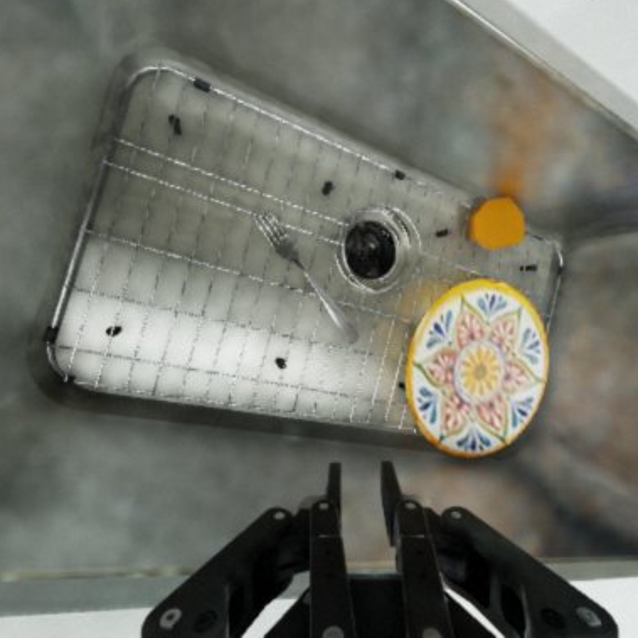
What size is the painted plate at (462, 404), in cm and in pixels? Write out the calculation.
Real span ~ 26.8 cm
Opposite edges: (476, 279), (476, 455)
Span in the image = 455 - 279 = 176 px
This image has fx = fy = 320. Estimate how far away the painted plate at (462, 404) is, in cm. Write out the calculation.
Depth = focal length * real span / span in the image = 320 * 26.8 / 176 = 48.7 cm
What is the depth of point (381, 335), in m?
0.482
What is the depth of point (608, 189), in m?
0.412
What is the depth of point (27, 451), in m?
0.255
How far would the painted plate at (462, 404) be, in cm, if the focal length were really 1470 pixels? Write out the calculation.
Depth = focal length * real span / span in the image = 1470 * 26.8 / 176 = 223.8 cm
